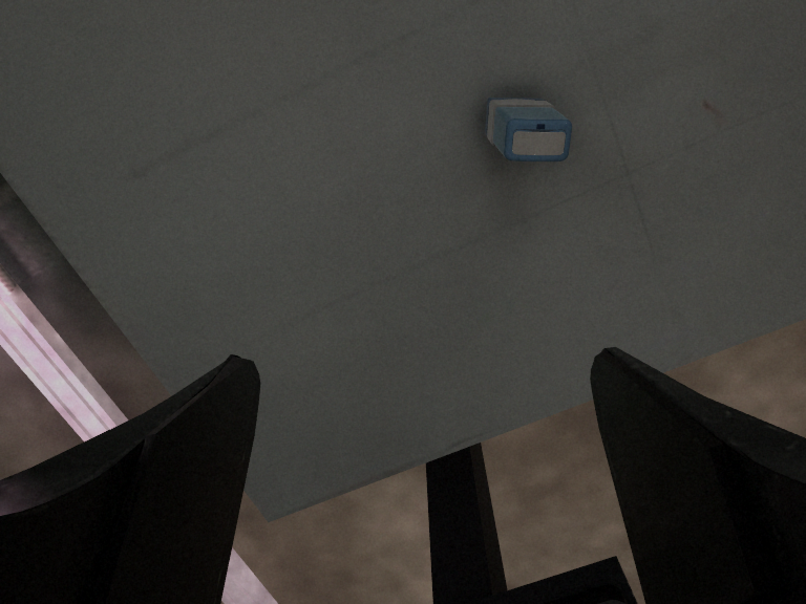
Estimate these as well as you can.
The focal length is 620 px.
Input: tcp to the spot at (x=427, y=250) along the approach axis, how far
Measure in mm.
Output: 115 mm
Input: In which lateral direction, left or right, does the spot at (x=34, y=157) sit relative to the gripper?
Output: left
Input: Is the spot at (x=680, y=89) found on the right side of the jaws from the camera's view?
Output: yes
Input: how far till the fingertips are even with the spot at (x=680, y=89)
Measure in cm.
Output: 14.6 cm
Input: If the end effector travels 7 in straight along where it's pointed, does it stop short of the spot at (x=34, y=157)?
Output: no
